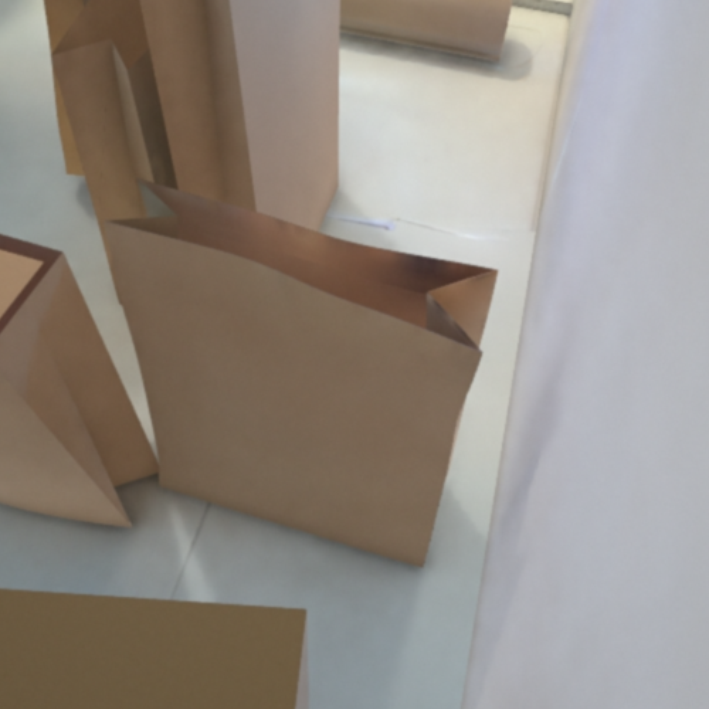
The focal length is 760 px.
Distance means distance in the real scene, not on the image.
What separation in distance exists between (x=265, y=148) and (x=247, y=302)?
176 mm

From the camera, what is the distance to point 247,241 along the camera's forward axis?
1.429 feet

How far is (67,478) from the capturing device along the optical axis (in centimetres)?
50.6

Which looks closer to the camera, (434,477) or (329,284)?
(329,284)

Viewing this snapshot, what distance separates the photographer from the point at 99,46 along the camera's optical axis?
0.507m

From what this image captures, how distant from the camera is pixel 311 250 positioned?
428mm

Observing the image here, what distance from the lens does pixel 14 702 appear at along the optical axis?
239 mm

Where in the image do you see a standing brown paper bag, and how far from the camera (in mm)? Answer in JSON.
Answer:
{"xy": [350, 402], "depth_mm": 455}

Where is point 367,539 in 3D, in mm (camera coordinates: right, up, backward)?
(10, -136, -571)

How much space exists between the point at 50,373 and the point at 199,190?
20.7 cm

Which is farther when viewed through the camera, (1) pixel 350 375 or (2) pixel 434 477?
(2) pixel 434 477

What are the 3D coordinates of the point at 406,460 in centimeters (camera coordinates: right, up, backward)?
(3.2, -6.6, -47.9)

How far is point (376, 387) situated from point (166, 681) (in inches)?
8.54

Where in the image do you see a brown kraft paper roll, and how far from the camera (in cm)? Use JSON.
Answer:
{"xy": [413, 17], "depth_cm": 91.8}

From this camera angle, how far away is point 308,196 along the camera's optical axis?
2.278 ft

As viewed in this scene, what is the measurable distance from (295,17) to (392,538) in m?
0.377

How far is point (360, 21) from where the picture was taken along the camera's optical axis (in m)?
0.940

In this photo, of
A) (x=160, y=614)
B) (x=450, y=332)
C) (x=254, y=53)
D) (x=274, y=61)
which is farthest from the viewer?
(x=274, y=61)

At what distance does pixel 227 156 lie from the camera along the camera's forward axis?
548mm
